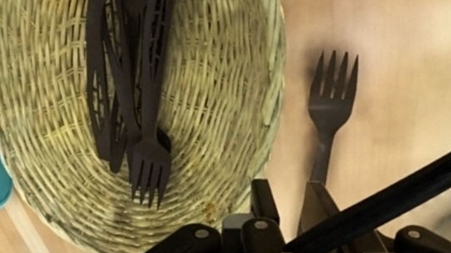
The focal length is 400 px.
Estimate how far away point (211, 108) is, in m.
0.224
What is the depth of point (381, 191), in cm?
9.9
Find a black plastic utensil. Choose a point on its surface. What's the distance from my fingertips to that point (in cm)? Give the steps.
Where the fingertips would meet: at (285, 201), depth ~ 16.8 cm
Black plastic utensil: at (323, 111), depth ~ 21.9 cm
Ahead = object depth - fingertip depth = 21.9 - 16.8 = 5.1 cm
Right of the fingertips ~ 3.2 cm
Down from the fingertips ~ -4.6 cm
Straight-line distance = sqrt(ahead**2 + right**2 + down**2) = sqrt(5.1**2 + 3.2**2 + (-4.6)**2) = 7.6 cm
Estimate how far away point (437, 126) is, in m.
0.208
